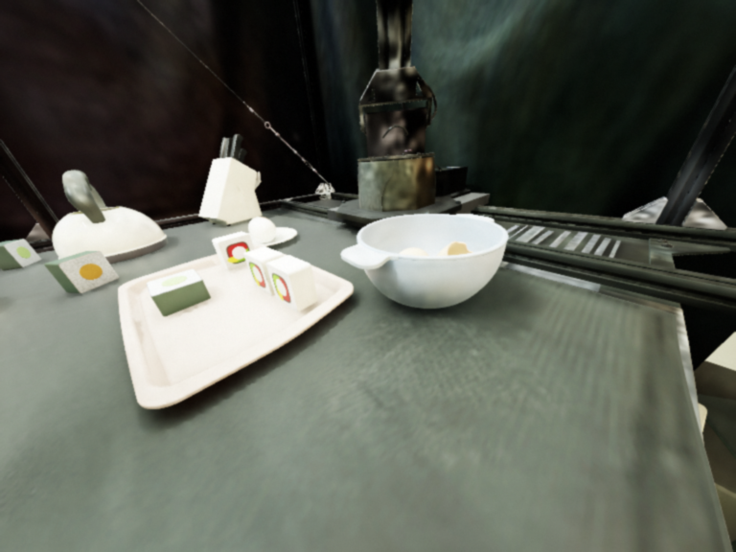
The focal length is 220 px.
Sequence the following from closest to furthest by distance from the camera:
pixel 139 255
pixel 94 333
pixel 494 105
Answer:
pixel 94 333, pixel 139 255, pixel 494 105

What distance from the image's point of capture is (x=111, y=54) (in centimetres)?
40.5

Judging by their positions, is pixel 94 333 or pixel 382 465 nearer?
pixel 382 465

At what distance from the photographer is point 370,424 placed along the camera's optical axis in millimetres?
105

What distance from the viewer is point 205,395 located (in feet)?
0.409

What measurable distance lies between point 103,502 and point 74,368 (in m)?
0.117

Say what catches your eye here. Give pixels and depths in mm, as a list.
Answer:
- dark green block (184, 295): 195 mm
- kettle (101, 227): 314 mm
- knife block (227, 178): 467 mm
- tray (169, 346): 158 mm
- white colander bowl (402, 276): 150 mm
- white block (295, 280): 171 mm

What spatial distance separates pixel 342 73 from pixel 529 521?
758mm

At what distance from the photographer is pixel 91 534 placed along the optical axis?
0.079m

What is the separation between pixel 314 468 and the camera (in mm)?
92

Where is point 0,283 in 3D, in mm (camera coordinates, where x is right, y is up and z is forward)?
(-481, -9, 289)

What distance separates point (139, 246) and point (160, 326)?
0.261 meters

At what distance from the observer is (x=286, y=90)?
60.7cm

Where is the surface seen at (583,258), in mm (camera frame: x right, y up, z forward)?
(197, 16, 202)

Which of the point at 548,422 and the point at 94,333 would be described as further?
the point at 94,333

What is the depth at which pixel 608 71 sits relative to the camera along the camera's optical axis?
0.275 m

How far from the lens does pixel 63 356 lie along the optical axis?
0.160 m

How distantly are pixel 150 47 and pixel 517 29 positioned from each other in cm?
66.4
